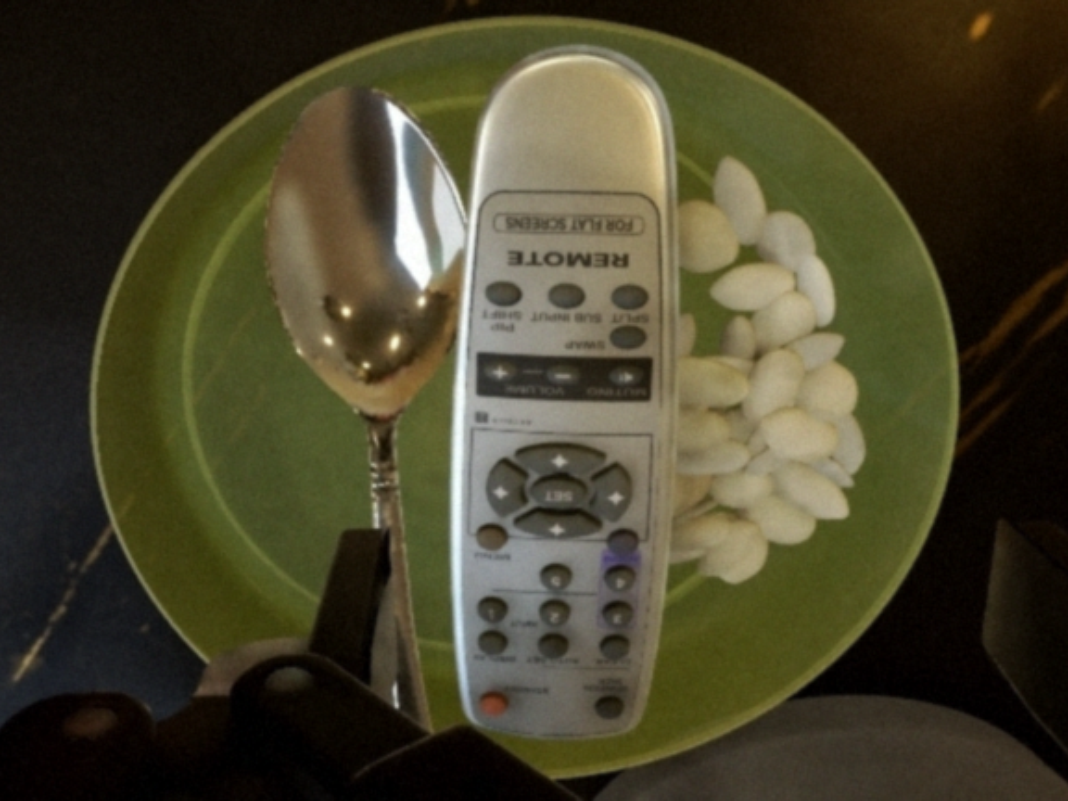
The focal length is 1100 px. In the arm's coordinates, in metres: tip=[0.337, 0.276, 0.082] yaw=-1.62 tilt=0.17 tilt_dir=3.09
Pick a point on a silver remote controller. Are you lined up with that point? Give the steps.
Silver remote controller: pixel (551, 536)
Where the gripper would land: (631, 388)
Offset right in the image ≈ -0.015 m
Offset up in the image ≈ -0.036 m
Image right, in the arm's axes = (cos(yaw), sin(yaw)) = (cos(-1.62), sin(-1.62)) = (-0.049, -0.999)
Image up, in the arm's axes = (-sin(yaw), cos(yaw)) = (0.999, -0.049)
Move = offset right × image right + offset up × image up = -0.015 × (-0.049, -0.999) + (-0.036) × (0.999, -0.049) = (-0.035, 0.017) m
Target = tip + move = (0.337, 0.276) + (-0.035, 0.017) = (0.302, 0.293) m
Length of the move = √((-0.035)² + 0.017²) = 0.039 m
Lined up (within 0.02 m)? 0.039 ≥ 0.02, so no
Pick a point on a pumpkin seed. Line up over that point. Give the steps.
Pumpkin seed: pixel (737, 182)
Where the gripper would land: (631, 388)
Offset right in the image ≈ 0.023 m
Offset up in the image ≈ 0.033 m
Image right, in the arm's axes = (cos(yaw), sin(yaw)) = (cos(-1.62), sin(-1.62)) = (-0.049, -0.999)
Image up, in the arm's axes = (-sin(yaw), cos(yaw)) = (0.999, -0.049)
Move = offset right × image right + offset up × image up = 0.023 × (-0.049, -0.999) + 0.033 × (0.999, -0.049) = (0.032, -0.025) m
Target = tip + move = (0.337, 0.276) + (0.032, -0.025) = (0.369, 0.251) m
Length of the move = √(0.032² + (-0.025)²) = 0.041 m
Lined up to begin with (within 0.02 m)? 0.041 ≥ 0.02, so no
